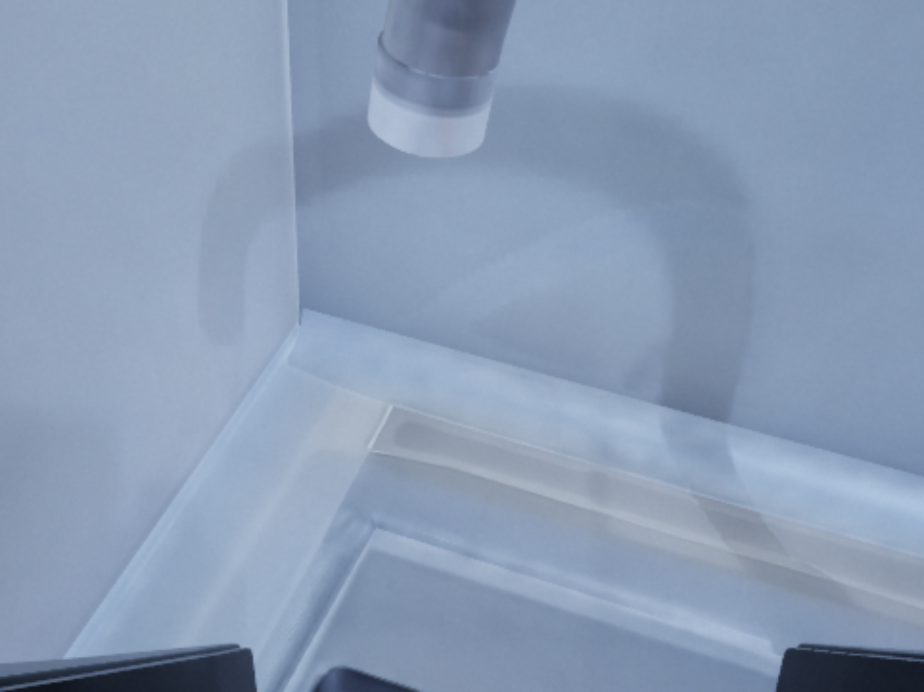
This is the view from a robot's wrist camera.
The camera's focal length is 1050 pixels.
Query: Say whether I should move up or down, in my camera's view, to point at the faucet spout seen at (430,89).
Result: up
Query: Is the gap between the fingertips and point (453,675) smaller than 0.2 m? Answer yes or no.
Result: no
Query: How far should I advance the hand so its fingertips are level with the faucet spout seen at (430,89)? A rough figure will do.
Result: 0.11 m
Query: Lateral offset, tool tip to the faucet spout seen at (430,89)? A rough figure will do.
Result: 0.01 m left
